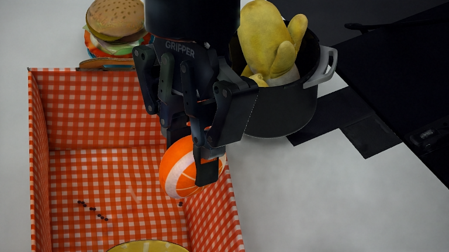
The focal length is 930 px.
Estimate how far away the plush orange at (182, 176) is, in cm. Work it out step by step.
Real span ~ 4.5 cm
Edge pixels: (170, 146), (190, 196)
Span in pixels = sqrt((190 - 170)**2 + (196 - 146)**2) = 54 px
Depth = focal length * real span / span in pixels = 930 * 4.5 / 54 = 77.5 cm
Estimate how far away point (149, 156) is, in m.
0.966
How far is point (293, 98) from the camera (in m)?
0.959
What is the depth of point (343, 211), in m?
0.945
